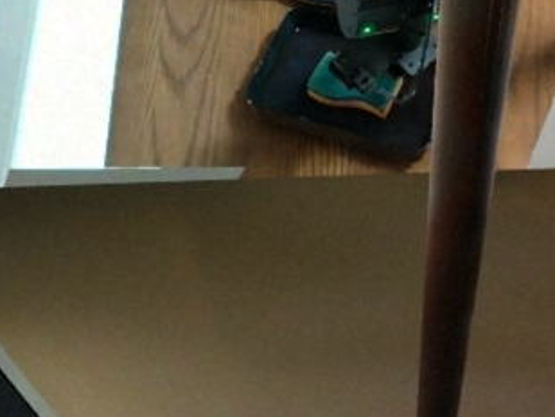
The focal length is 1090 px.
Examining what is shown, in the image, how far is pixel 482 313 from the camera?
1003 mm

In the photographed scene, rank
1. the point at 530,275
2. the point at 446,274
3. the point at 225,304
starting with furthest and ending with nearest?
the point at 225,304 → the point at 530,275 → the point at 446,274

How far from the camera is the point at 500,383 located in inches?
45.49

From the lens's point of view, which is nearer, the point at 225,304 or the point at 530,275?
the point at 530,275

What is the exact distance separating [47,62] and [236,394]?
445mm

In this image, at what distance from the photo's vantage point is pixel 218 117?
1.567 m

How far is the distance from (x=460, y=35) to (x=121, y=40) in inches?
44.41

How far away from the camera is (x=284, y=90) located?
61.97 inches

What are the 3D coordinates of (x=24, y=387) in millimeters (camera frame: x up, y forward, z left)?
(-193, 1171, 273)

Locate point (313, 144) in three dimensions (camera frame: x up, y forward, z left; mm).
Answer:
(89, 1531, -50)

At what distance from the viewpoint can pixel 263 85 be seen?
5.146 ft

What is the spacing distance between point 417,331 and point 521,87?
0.616m

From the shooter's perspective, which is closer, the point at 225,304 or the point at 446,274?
the point at 446,274

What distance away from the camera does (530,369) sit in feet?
3.667

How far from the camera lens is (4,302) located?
3.296 feet

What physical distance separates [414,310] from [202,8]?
32.11 inches

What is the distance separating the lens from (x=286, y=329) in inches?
41.14

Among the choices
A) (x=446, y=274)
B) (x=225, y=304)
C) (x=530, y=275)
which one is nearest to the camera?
(x=446, y=274)

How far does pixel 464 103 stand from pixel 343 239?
10.50 inches

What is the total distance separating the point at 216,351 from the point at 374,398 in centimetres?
20.7

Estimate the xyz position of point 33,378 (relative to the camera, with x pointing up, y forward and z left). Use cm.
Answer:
(-18.4, 117.8, 26.4)

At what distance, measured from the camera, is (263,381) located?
1170 mm
